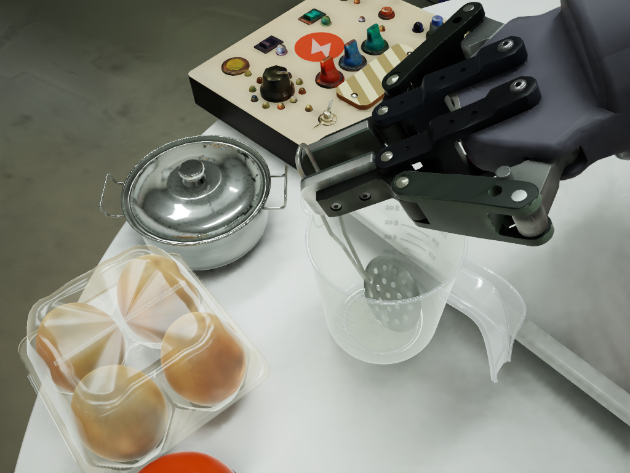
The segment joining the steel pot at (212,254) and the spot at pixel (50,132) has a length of 141.5 cm.
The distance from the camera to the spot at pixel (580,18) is 21.7 cm.
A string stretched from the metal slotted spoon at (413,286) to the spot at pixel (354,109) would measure 15.5 cm.
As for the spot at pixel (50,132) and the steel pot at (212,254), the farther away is the spot at pixel (50,132).
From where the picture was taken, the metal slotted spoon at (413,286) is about 38.1 cm away.
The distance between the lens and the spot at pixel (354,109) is 46.7 cm.
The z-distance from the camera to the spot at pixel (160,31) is 190.3 cm.
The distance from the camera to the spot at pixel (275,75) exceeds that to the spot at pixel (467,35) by 18.2 cm.
